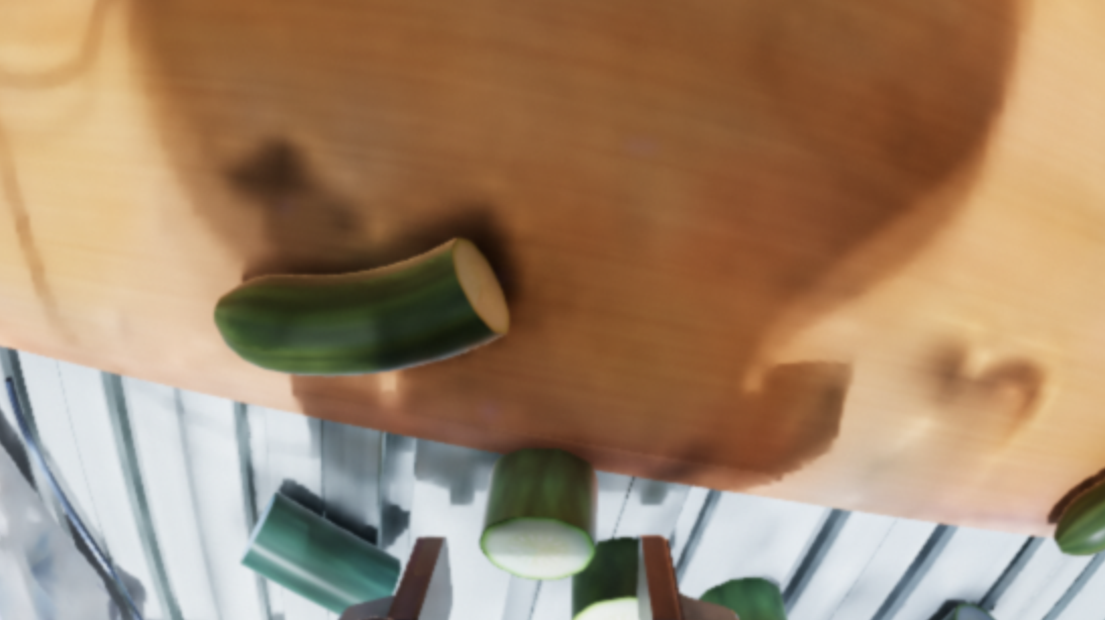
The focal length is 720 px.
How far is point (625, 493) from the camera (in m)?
0.21
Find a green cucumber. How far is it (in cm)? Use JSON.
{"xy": [445, 316], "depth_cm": 14.4}
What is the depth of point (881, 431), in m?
0.19
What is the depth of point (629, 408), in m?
0.18
